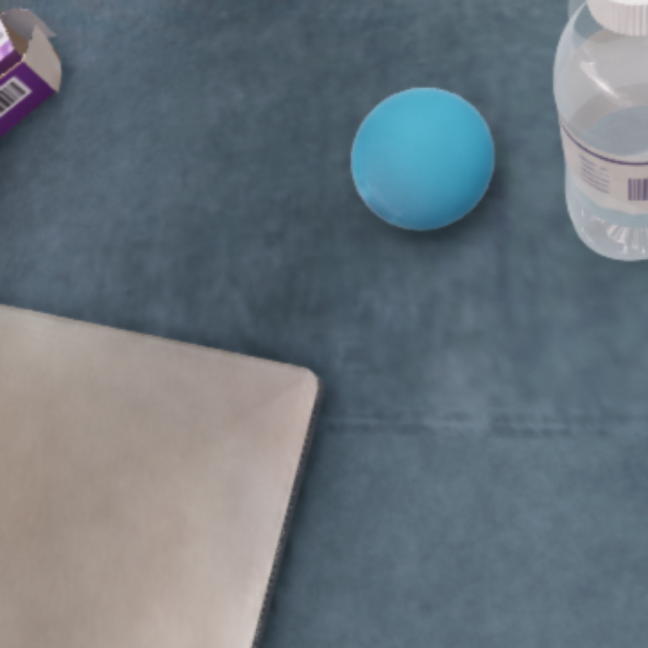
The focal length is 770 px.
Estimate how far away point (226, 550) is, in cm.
35.2
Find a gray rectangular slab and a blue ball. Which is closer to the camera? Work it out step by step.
Gray rectangular slab: pixel (45, 507), depth ≈ 40.0 cm
Blue ball: pixel (405, 174), depth ≈ 33.1 cm
Comparison: 33.1 < 40.0
Closer: blue ball
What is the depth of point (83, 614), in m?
0.371
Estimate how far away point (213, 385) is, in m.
0.383
